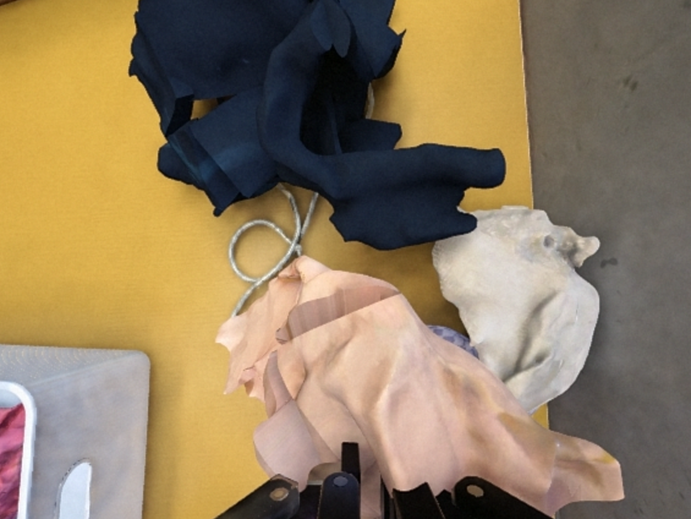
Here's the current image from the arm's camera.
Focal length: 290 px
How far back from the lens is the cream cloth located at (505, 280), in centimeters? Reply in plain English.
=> The camera is separated from the cream cloth located at (505, 280) by 28.8 cm.
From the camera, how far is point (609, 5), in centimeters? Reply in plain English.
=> Measured from the camera, point (609, 5) is 29.3 cm away.
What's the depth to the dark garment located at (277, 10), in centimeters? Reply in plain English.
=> The distance from the camera to the dark garment located at (277, 10) is 23.5 cm.
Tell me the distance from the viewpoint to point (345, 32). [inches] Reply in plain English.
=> Point (345, 32) is at a depth of 8.5 in.
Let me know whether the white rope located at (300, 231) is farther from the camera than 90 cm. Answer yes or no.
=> no
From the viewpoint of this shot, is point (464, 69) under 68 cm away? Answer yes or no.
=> yes
